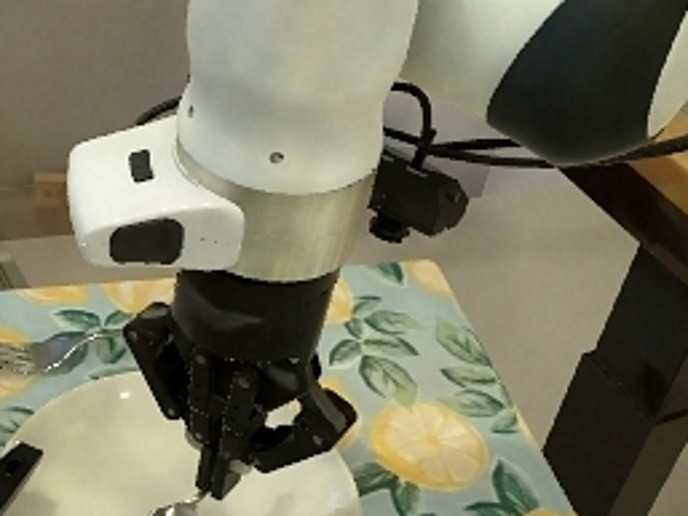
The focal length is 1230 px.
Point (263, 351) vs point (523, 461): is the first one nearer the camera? Yes.
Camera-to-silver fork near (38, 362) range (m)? Around 0.809m.
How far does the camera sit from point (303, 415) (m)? Around 0.593m.
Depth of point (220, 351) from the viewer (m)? Around 0.563m.
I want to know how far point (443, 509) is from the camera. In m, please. Around 0.775m.
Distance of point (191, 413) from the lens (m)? Around 0.641m.
